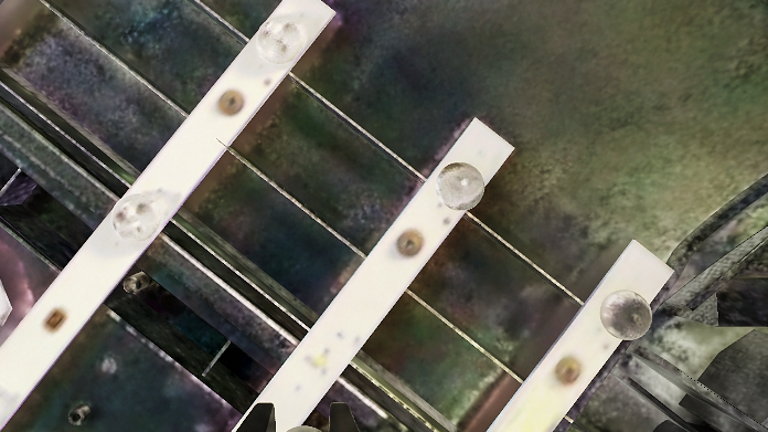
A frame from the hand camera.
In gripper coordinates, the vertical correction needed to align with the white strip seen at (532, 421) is 3.0 centimetres down.
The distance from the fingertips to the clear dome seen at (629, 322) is 10.3 centimetres.
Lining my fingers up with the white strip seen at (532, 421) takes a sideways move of 7.2 centimetres to the right.
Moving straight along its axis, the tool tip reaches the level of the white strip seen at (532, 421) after 2.3 centimetres.
